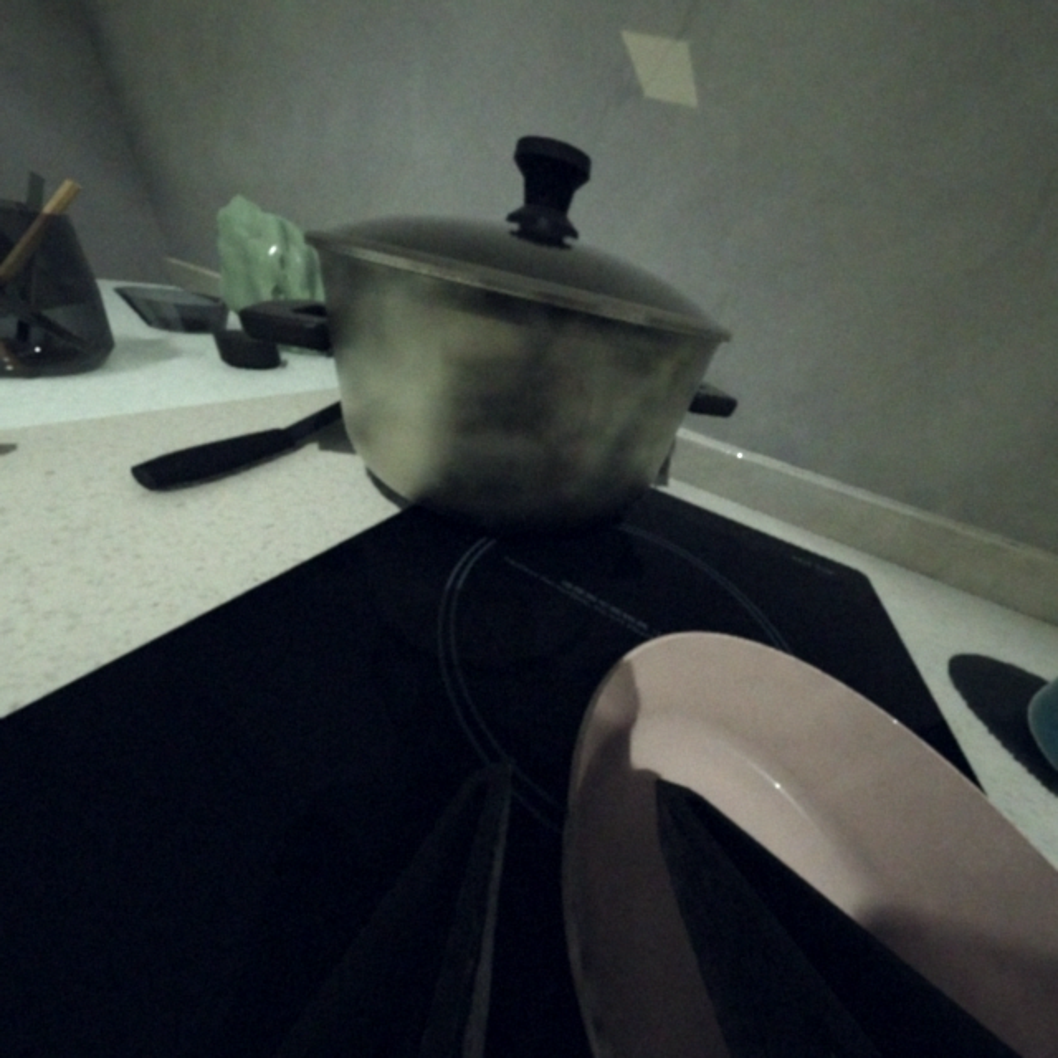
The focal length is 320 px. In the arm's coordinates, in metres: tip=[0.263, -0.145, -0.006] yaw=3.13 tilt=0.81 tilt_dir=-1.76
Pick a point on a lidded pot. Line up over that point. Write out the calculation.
Lidded pot: pixel (536, 242)
Where the gripper would land: (523, 847)
Error right in the image: about -0.024 m (measured in the arm's xy plane; from this camera angle, the point appears right of the landing spot)
Error up in the image: about 0.156 m
Image right, in the arm's axes = (cos(yaw), sin(yaw)) = (cos(3.13), sin(3.13)) = (-1.000, 0.012)
Image up, in the arm's axes = (-sin(yaw), cos(yaw)) = (-0.012, -1.000)
Move = error right * image right + error up * image up = -0.024 * (-1.000, 0.012) + 0.156 * (-0.012, -1.000) = (0.022, -0.156) m
Goal = tip + move = (0.263, -0.145) + (0.022, -0.156) = (0.285, -0.301) m
Length of the move = sqrt(0.022^2 + (-0.156)^2) = 0.158 m
Already lined up (within 0.02 m)? 0.158 >= 0.02, so no
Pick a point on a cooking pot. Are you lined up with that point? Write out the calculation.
Cooking pot: pixel (400, 338)
Where the gripper would land: (523, 847)
Error right in the image: about -0.073 m
Error up in the image: about 0.135 m
Image right, in the arm's axes = (cos(yaw), sin(yaw)) = (cos(3.13), sin(3.13)) = (-1.000, 0.012)
Image up, in the arm's axes = (-sin(yaw), cos(yaw)) = (-0.012, -1.000)
Move = error right * image right + error up * image up = -0.073 * (-1.000, 0.012) + 0.135 * (-0.012, -1.000) = (0.071, -0.136) m
Goal = tip + move = (0.263, -0.145) + (0.071, -0.136) = (0.334, -0.281) m
Length of the move = sqrt(0.071^2 + (-0.136)^2) = 0.153 m
Lined up (within 0.02 m)? 0.153 >= 0.02, so no
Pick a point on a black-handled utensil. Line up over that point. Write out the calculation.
Black-handled utensil: pixel (195, 467)
Where the gripper would land: (523, 847)
Error right in the image: about -0.204 m
Error up in the image: about 0.157 m
Image right, in the arm's axes = (cos(yaw), sin(yaw)) = (cos(3.13), sin(3.13)) = (-1.000, 0.012)
Image up, in the arm's axes = (-sin(yaw), cos(yaw)) = (-0.012, -1.000)
Move = error right * image right + error up * image up = -0.204 * (-1.000, 0.012) + 0.157 * (-0.012, -1.000) = (0.202, -0.159) m
Goal = tip + move = (0.263, -0.145) + (0.202, -0.159) = (0.465, -0.304) m
Length of the move = sqrt(0.202^2 + (-0.159)^2) = 0.257 m
Already lined up (within 0.02 m)? 0.257 >= 0.02, so no
